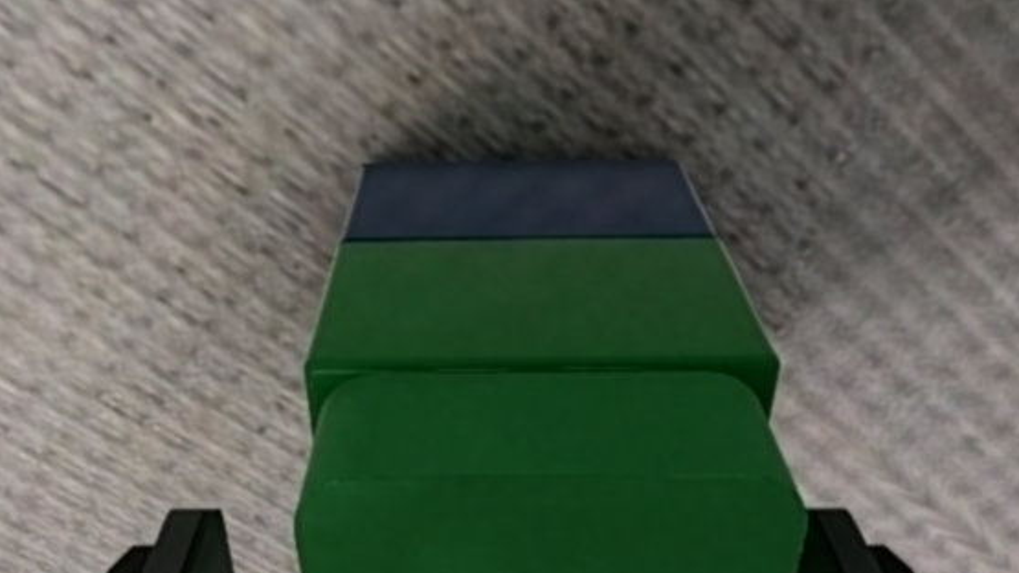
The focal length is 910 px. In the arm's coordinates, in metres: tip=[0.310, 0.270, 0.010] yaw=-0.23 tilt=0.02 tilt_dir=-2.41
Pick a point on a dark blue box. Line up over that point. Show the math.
Dark blue box: pixel (564, 195)
Where the gripper would land: (503, 493)
Offset right in the image ≈ 0.011 m
Offset up in the image ≈ 0.035 m
Image right, in the arm's axes = (cos(yaw), sin(yaw)) = (cos(-0.23), sin(-0.23)) = (0.974, -0.228)
Image up, in the arm's axes = (-sin(yaw), cos(yaw)) = (0.228, 0.974)
Move = offset right × image right + offset up × image up = 0.011 × (0.974, -0.228) + 0.035 × (0.228, 0.974) = (0.019, 0.032) m
New position = tip + move = (0.310, 0.270) + (0.019, 0.032) = (0.329, 0.302) m
Length of the move = √(0.019² + 0.032²) = 0.037 m
Lined up before the move (within 0.02 m)? 0.037 ≥ 0.02, so no
